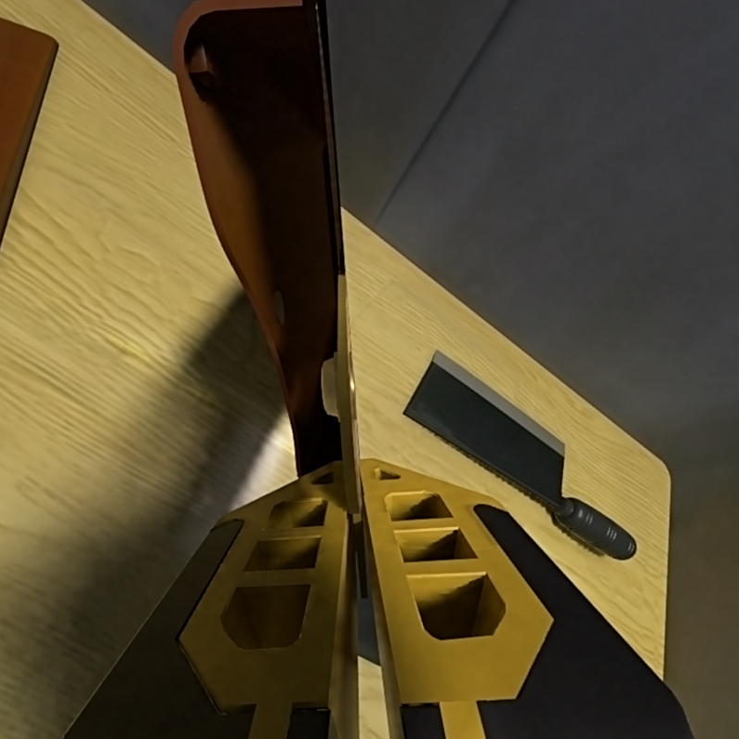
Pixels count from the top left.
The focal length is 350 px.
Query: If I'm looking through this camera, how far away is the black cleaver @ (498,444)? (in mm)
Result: 358
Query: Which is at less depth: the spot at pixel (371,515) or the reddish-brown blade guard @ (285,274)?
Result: spot at pixel (371,515)
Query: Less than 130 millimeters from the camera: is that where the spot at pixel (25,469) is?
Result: no
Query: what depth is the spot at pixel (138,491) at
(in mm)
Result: 216
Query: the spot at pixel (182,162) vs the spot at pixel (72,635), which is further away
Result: spot at pixel (182,162)
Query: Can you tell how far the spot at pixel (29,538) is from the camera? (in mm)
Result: 184
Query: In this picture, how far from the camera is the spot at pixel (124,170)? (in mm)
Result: 278
